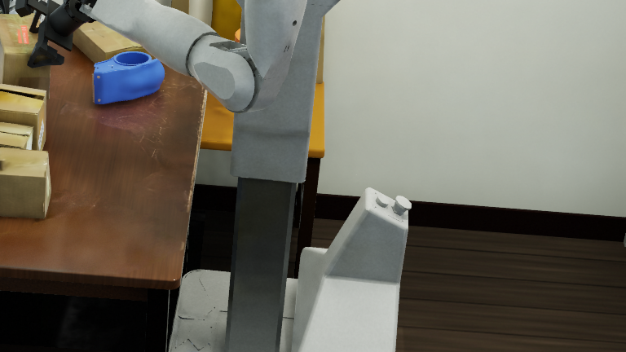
point-to-point distance the blue tape dispenser near column 129, row 82–point column 274, row 72	63 cm.
point column 527, row 125/the blue tape dispenser near column 129, row 82 closer to camera	The blue tape dispenser near column 129, row 82.
point column 249, row 90 distance from viewpoint	284 cm.
range to point column 274, row 72	284 cm.
range offset point column 2, row 343 behind point column 213, row 88	100 cm.
